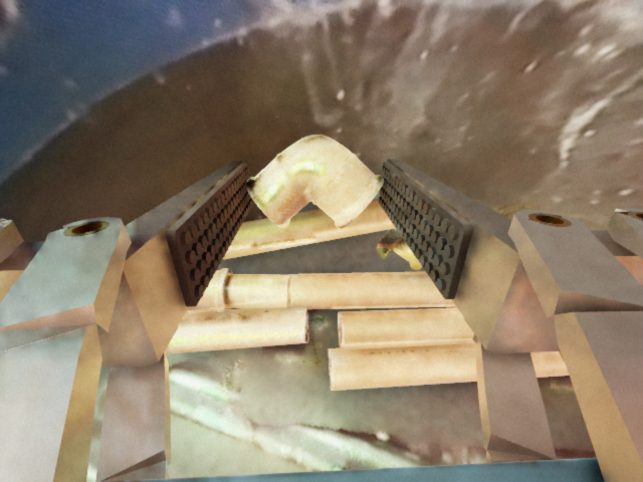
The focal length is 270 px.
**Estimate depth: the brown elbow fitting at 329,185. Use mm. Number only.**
109

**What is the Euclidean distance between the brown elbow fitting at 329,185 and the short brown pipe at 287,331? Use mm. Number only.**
76

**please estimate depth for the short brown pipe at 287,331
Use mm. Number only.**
137

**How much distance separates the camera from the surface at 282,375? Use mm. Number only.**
148

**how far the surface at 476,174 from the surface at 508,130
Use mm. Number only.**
29

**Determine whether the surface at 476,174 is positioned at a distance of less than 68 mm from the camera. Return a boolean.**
False

